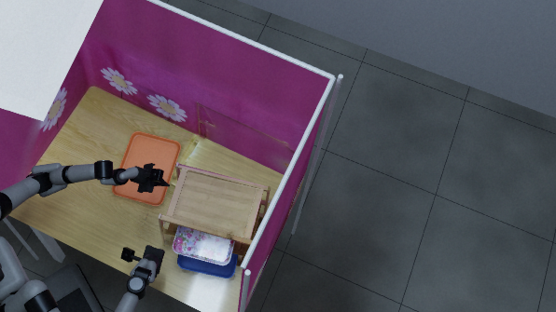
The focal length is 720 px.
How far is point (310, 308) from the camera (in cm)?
344.0
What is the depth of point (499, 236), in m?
3.61
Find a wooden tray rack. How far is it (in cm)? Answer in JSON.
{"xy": [215, 202], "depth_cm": 263.8}
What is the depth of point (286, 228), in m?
3.64
